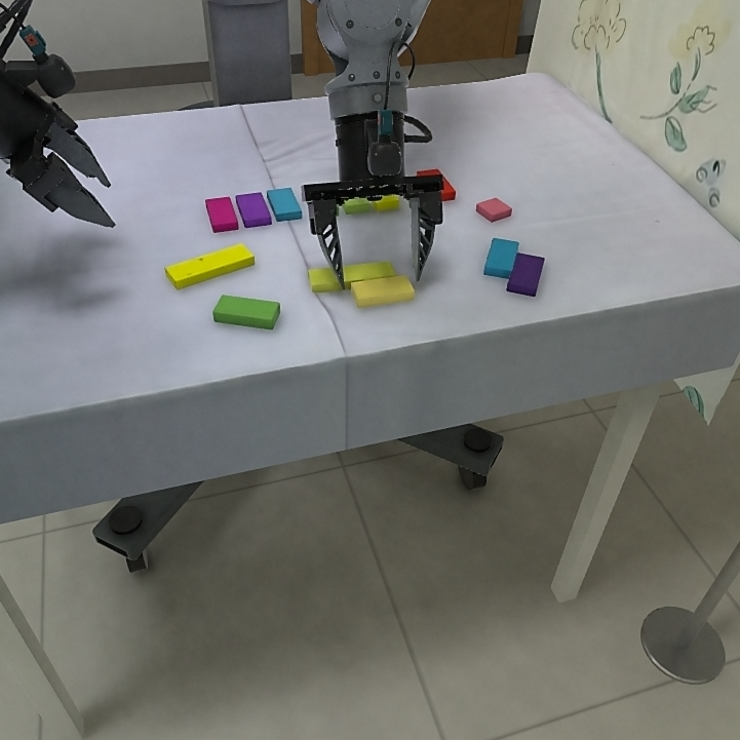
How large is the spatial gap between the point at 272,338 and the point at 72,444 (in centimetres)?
20.5

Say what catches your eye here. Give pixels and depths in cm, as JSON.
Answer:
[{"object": "dark purple block", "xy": [521, 282], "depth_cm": 76.2}, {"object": "long yellow-green block", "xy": [359, 272], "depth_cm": 76.8}, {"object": "pale yellow block", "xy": [393, 290], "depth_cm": 74.3}, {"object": "blue block", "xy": [500, 269], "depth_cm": 78.1}, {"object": "green block", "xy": [263, 313], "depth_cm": 70.9}, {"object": "magenta block", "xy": [225, 217], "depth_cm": 84.4}]

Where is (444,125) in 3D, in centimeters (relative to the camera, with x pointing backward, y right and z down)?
(-107.2, 11.0, -35.9)

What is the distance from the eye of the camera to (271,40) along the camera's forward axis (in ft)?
3.659

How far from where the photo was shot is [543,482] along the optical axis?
152.7 centimetres

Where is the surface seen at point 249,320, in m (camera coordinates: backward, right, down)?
(-0.708, -0.117, -0.048)

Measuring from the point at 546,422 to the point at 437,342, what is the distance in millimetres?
1018

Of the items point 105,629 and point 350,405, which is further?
point 105,629

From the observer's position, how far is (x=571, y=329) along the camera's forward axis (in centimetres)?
75.5

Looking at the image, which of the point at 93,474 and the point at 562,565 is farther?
the point at 562,565

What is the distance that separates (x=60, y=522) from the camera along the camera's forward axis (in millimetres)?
1419

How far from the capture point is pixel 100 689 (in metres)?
1.183

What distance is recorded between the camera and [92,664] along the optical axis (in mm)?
1213

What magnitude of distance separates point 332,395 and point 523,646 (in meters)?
0.772

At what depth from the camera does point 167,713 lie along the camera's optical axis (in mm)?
1158

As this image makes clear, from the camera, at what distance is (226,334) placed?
0.706m

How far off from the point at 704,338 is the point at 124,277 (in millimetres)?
648

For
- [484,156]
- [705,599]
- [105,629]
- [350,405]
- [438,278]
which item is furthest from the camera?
[105,629]
